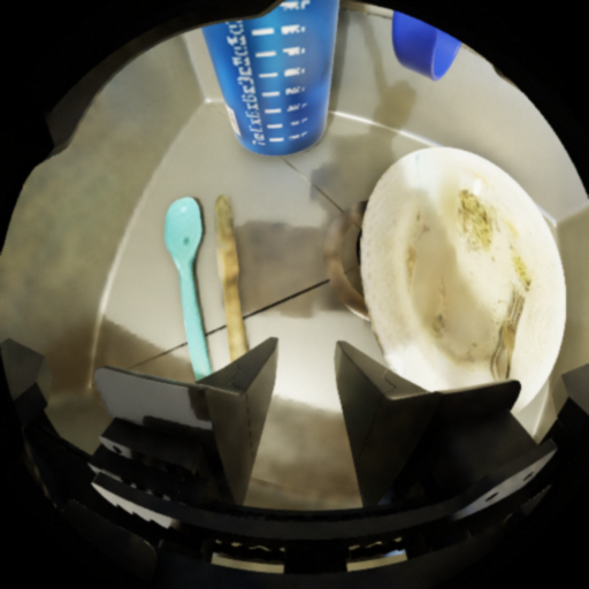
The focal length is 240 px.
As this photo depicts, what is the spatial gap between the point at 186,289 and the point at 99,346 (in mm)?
131

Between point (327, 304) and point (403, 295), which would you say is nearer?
point (403, 295)

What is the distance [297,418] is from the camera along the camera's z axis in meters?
0.174

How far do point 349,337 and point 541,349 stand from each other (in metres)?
0.216

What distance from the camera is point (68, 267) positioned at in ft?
0.460

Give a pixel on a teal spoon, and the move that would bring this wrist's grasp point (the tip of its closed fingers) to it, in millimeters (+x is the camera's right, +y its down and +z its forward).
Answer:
(186, 211), offset (-106, -104, 87)

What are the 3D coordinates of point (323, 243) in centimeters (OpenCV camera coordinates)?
(2.4, -4.3, 19.4)

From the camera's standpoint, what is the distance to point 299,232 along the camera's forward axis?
0.196 m

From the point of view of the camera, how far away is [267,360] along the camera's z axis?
80mm

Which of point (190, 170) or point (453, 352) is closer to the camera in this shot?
point (453, 352)

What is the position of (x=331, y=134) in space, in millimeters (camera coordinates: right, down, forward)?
(40, -172, 212)

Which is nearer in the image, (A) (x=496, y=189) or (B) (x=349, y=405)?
(B) (x=349, y=405)

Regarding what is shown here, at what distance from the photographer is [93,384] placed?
0.594ft

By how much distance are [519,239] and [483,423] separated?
0.276 m

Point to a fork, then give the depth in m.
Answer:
(510, 333), 0.165 m

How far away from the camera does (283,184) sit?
204 mm

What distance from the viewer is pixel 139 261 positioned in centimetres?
19.8

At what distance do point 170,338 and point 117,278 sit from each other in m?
0.092

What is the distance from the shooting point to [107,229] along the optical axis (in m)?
0.176
